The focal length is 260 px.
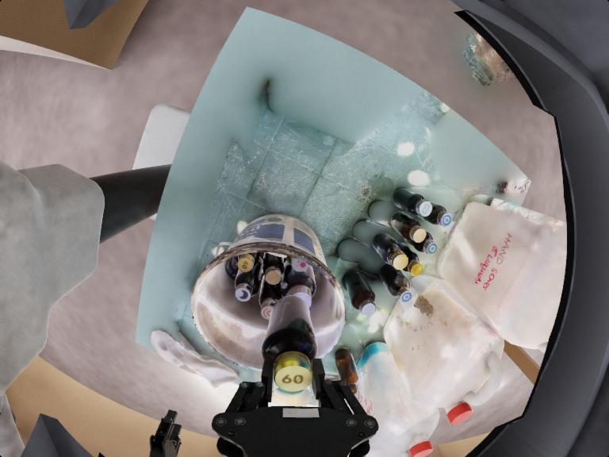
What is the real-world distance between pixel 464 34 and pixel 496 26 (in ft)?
5.777

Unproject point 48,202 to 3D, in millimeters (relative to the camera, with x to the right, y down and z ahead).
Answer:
(-308, -31, 206)

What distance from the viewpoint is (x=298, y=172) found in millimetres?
502

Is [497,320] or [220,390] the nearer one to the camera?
[497,320]

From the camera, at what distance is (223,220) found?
522 millimetres

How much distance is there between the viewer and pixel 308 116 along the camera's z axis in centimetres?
47.1

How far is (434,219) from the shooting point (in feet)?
1.515

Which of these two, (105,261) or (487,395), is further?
(105,261)

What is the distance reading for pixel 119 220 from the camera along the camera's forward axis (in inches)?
16.11

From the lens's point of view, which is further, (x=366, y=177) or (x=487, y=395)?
(x=366, y=177)

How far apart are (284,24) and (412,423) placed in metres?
0.837

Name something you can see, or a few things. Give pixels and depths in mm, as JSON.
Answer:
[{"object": "white cloth", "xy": [193, 362], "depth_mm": 608}, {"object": "dark brown bottle", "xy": [359, 287], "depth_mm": 501}]

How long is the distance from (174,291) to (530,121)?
2097 millimetres

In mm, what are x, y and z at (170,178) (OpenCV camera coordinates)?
(-280, -105, 489)

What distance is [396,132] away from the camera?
1.596 feet

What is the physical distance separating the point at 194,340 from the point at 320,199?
1.607 ft

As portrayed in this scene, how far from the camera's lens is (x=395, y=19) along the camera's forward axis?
3.300 feet

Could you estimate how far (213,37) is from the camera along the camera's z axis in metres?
1.002
